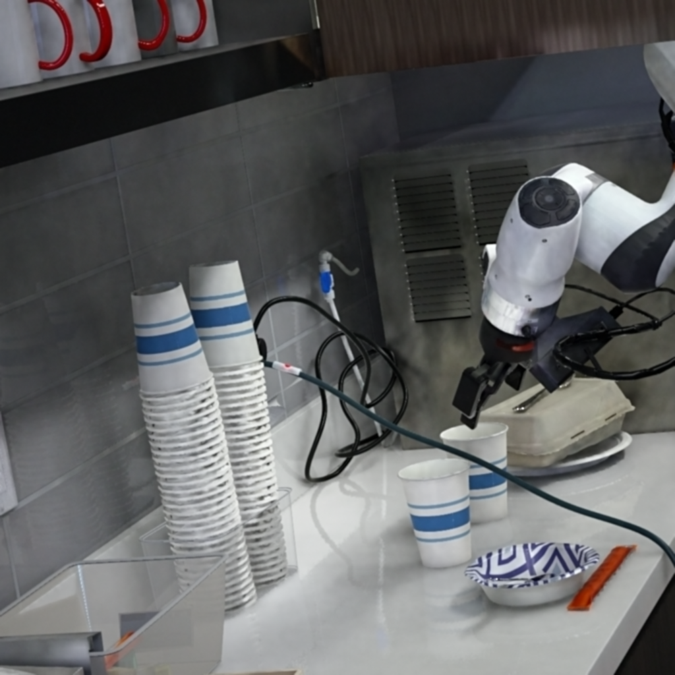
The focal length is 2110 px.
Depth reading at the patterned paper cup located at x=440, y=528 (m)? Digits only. 2.53
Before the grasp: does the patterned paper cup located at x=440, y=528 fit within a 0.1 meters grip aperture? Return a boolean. True
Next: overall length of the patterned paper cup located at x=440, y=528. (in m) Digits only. 0.14
